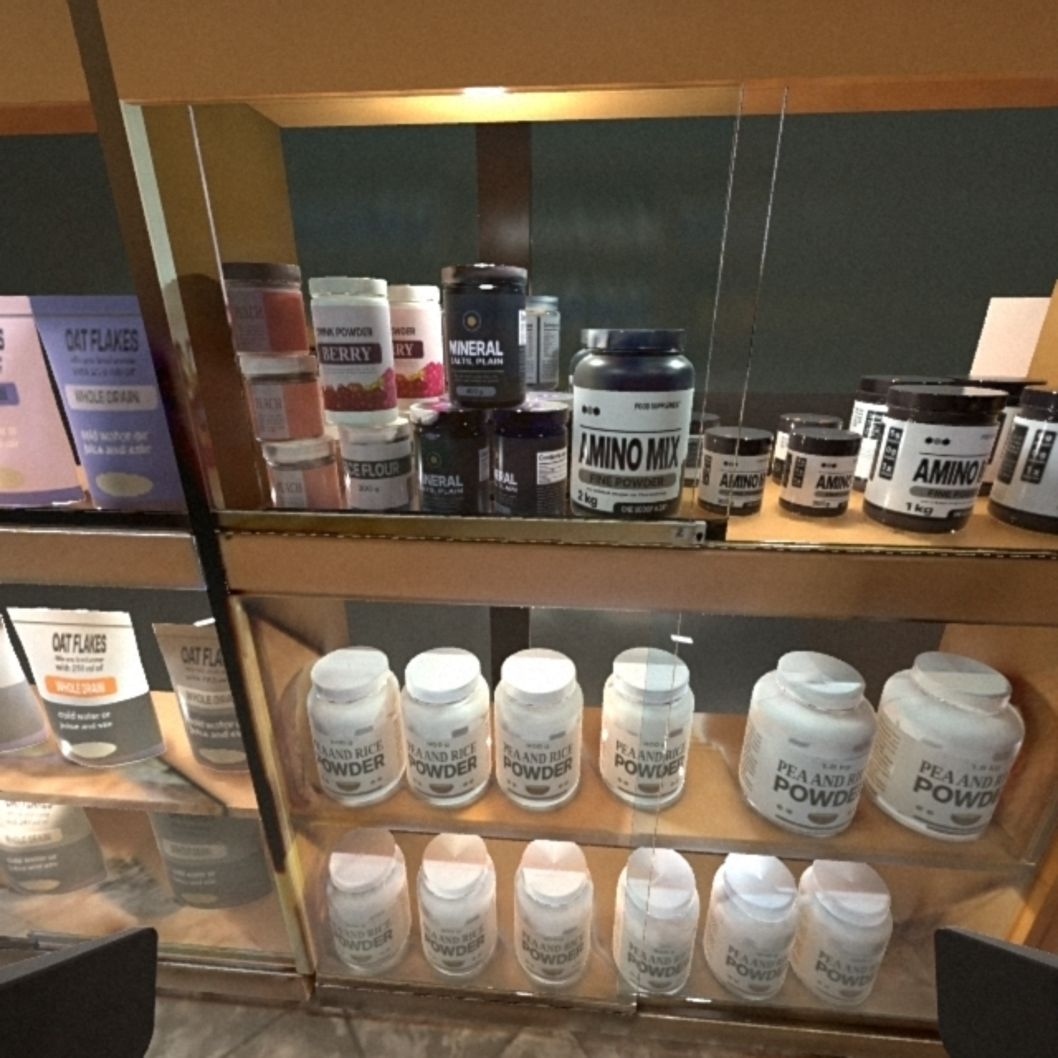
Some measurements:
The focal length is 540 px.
3cm wide hole, the sliding glass door at [751, 217] pass or not
Write 1 for yes and 0 for no.

0

the small black tub at [807, 486] vs the glass door at [491, 837], which is further away

the glass door

Need the closer of the sliding glass door at [751, 217] and the large black tub at [931, 488] to the camera.

The sliding glass door is closer.

